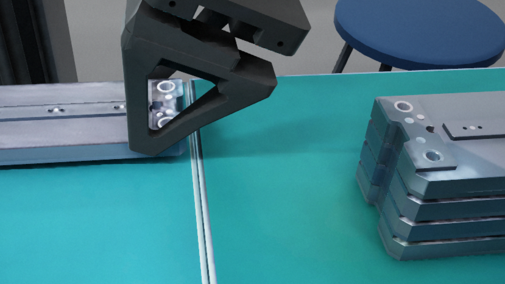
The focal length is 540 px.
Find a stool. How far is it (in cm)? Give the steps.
Position in the image: (450, 30)
Endpoints: (335, 28), (503, 21)
Apparent span = √((503 − 335)² + (28 − 21)²) = 168 px
True span ≈ 31.6 cm
Depth = focal length × true span ÷ apparent span = 540 × 31.6 ÷ 168 = 101.6 cm
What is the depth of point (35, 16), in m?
0.562
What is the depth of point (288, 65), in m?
1.702
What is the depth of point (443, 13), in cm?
103.7
